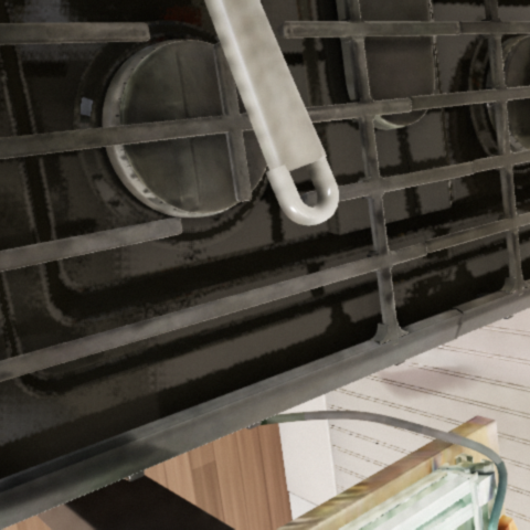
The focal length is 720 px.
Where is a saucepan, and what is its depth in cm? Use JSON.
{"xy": [294, 135], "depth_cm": 30.5}
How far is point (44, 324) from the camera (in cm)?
39.0
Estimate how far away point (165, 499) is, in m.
0.750
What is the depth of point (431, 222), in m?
0.590
